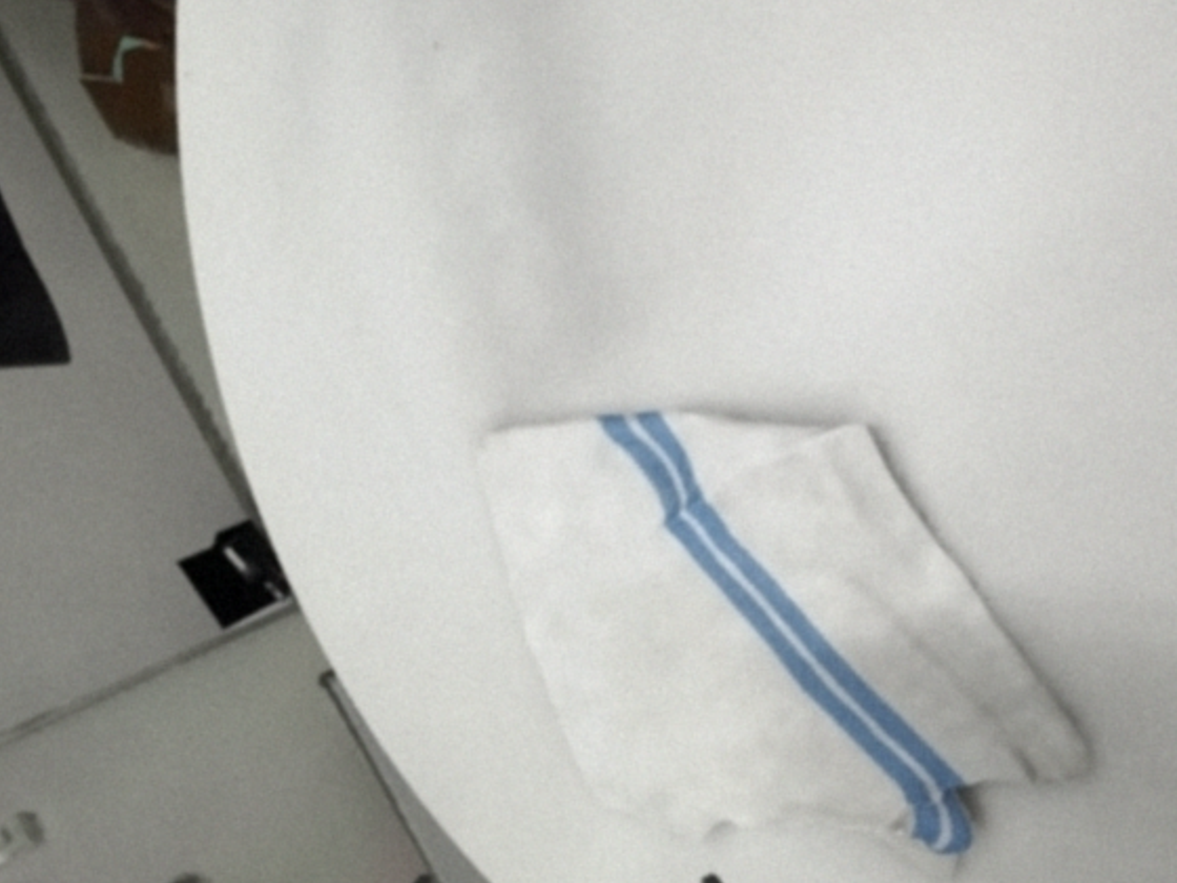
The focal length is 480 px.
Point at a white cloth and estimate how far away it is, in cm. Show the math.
Pixel: (719, 690)
Endpoints: (594, 416), (893, 846)
Size in pixels = sqrt((893 - 594)**2 + (846 - 416)**2) = 524 px
Actual size ~ 22.5 cm
Distance = focal length * actual size / size in pixels = 480 * 22.5 / 524 = 20.6 cm
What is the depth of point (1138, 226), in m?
0.12
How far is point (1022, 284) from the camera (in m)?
0.13
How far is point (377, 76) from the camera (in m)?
0.26
